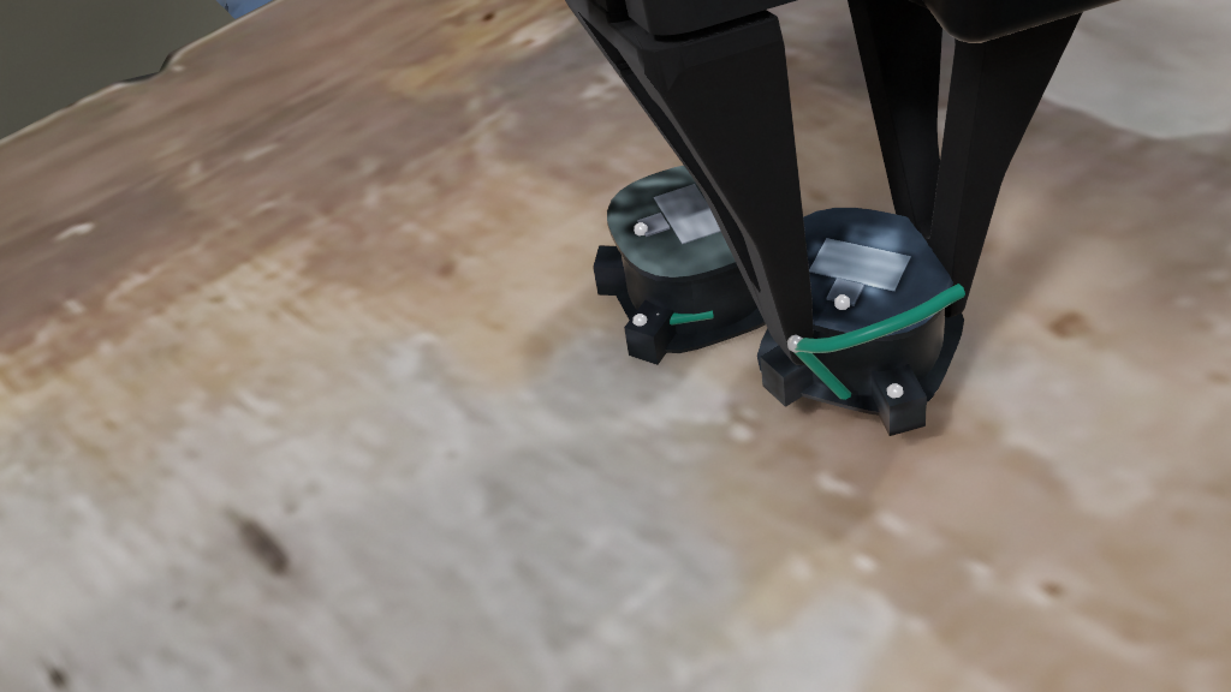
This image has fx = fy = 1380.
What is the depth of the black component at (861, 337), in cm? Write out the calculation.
True span ≈ 3.8 cm
Edges: (838, 405), (903, 216)
Span in pixels = √((903 − 838)² + (405 − 216)²) = 200 px
Depth = focal length × true span / span in pixels = 1380 × 3.8 / 200 = 26.2 cm
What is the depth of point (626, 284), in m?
0.298
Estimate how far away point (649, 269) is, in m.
0.277
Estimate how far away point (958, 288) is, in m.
0.229
